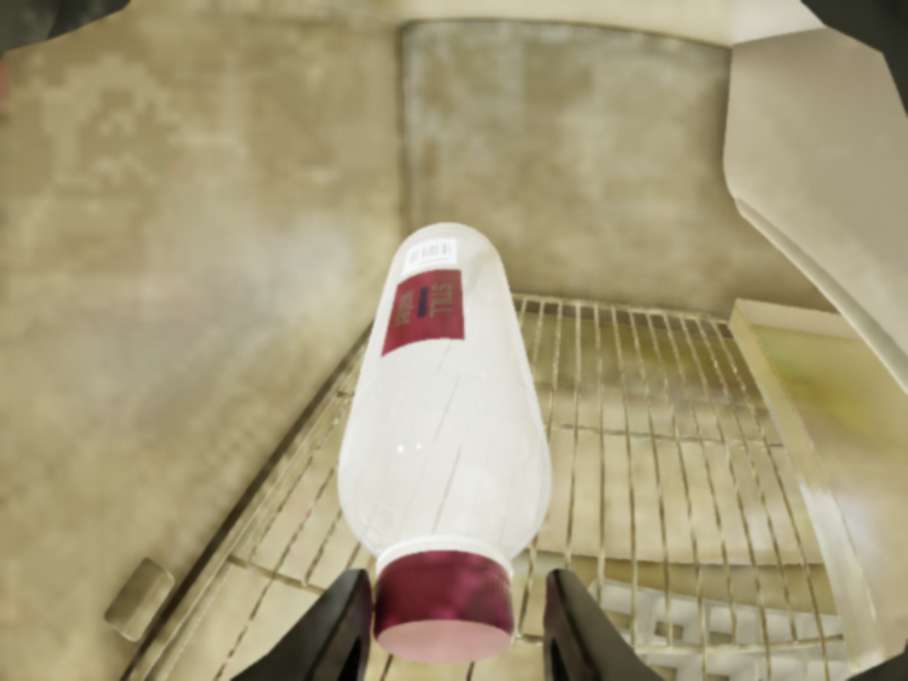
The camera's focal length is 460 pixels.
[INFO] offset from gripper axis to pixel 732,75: Right by 143 mm / up by 146 mm
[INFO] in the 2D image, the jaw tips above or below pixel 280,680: Above
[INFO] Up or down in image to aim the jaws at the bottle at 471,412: Up
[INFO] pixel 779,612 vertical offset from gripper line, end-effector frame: Down by 173 mm
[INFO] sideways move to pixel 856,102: Right by 117 mm
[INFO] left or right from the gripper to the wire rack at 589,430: Right
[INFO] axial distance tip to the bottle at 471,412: 27 mm
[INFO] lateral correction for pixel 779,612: Right
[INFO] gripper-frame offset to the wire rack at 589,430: Right by 54 mm / down by 19 mm / forward by 94 mm
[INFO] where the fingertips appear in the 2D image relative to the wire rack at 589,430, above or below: Below
